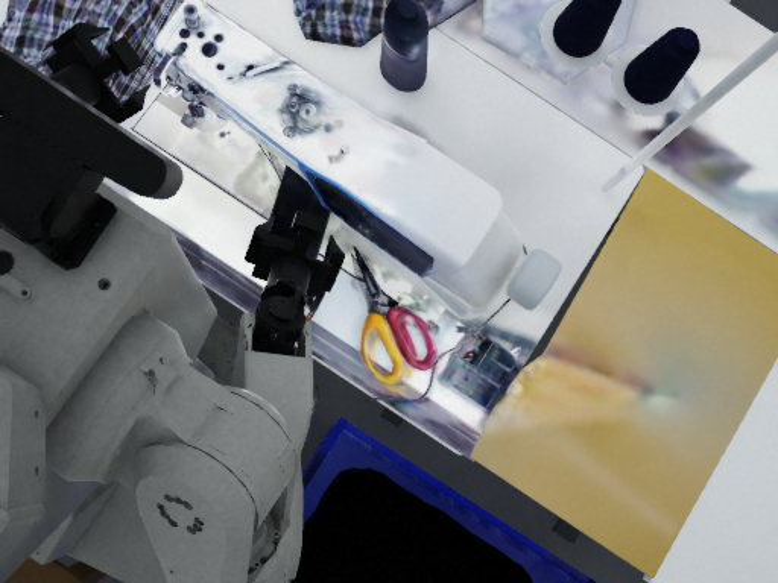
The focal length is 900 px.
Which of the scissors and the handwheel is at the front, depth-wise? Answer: the handwheel
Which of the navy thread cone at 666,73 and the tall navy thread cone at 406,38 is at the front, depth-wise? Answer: the navy thread cone
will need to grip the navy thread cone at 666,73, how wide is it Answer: ~2 in
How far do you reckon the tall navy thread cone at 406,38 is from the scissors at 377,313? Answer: ~16 in
